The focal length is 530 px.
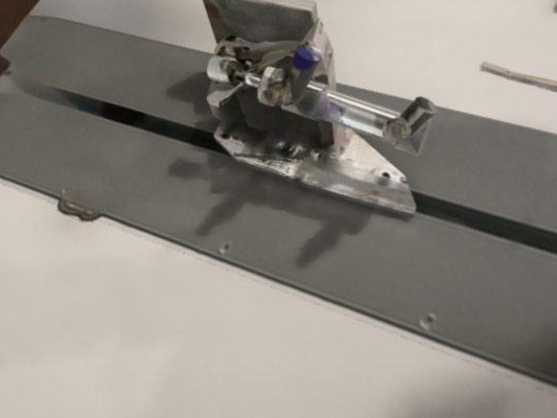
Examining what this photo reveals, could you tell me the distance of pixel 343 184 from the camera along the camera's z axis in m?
0.295

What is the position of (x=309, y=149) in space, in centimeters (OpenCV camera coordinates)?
(1.8, -3.4, 31.0)

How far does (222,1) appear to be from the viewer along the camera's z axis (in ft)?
0.987

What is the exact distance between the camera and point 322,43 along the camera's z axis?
0.267 m

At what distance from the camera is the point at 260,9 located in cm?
29.3

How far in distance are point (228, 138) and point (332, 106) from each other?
91mm

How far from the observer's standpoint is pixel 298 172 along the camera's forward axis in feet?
0.996

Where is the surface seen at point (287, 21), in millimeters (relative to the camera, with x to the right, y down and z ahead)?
(5, -102, 291)

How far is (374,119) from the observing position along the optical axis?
0.246 meters

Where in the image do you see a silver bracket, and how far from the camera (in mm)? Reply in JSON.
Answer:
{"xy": [274, 101], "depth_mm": 234}

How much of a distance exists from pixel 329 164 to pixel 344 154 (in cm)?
1.1

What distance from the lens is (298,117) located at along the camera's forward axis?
11.68 inches

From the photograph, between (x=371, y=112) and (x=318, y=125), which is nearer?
(x=371, y=112)

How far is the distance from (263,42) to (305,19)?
0.120 feet

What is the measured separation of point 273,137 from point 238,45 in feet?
0.190

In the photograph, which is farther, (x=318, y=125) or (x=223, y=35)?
(x=223, y=35)

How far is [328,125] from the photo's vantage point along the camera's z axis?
293 mm

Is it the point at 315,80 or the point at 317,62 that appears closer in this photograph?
the point at 317,62
